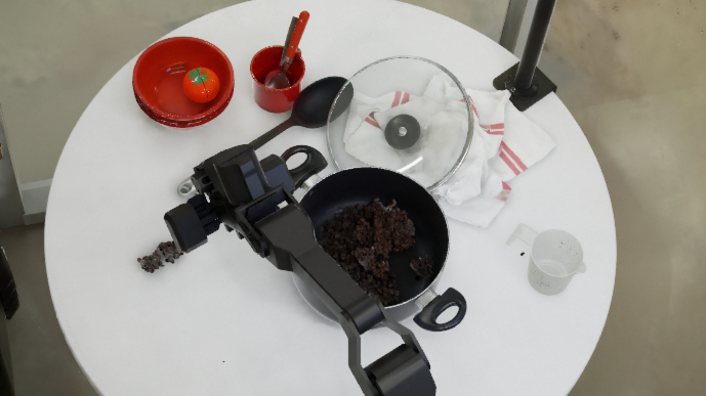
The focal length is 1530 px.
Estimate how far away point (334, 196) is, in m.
2.430
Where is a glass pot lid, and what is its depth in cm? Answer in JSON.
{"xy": [430, 131], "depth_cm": 248.7}
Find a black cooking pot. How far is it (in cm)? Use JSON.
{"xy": [424, 217], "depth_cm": 242.2}
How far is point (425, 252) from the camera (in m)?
2.426
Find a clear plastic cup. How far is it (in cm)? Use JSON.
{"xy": [555, 261], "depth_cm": 243.8}
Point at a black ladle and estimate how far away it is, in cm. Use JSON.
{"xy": [316, 108], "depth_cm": 254.5}
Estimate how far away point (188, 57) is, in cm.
252.6
